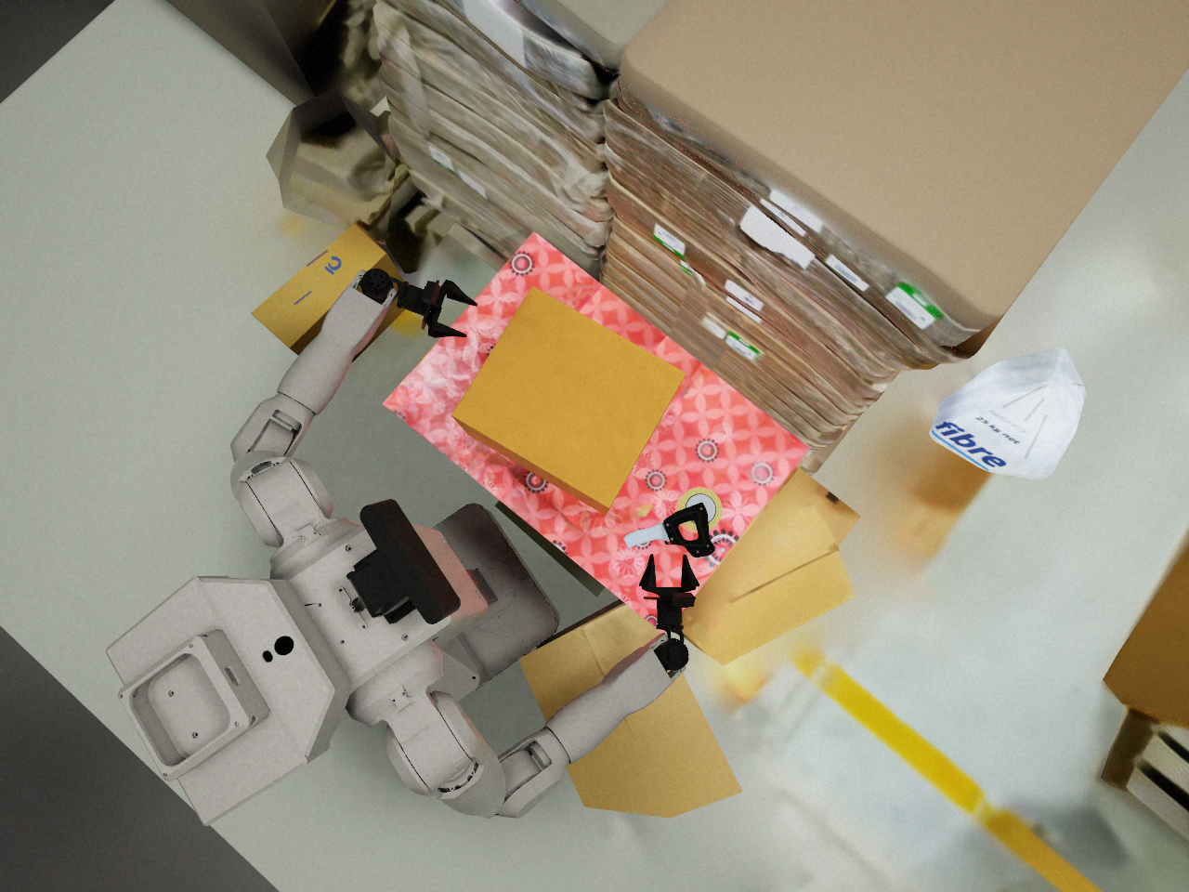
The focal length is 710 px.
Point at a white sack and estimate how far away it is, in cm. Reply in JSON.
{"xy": [1027, 392], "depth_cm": 193.1}
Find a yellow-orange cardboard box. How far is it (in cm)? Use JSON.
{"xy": [547, 400], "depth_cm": 161.4}
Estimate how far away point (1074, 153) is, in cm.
110.2
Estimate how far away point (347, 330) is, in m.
1.526
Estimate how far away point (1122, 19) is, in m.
1.148
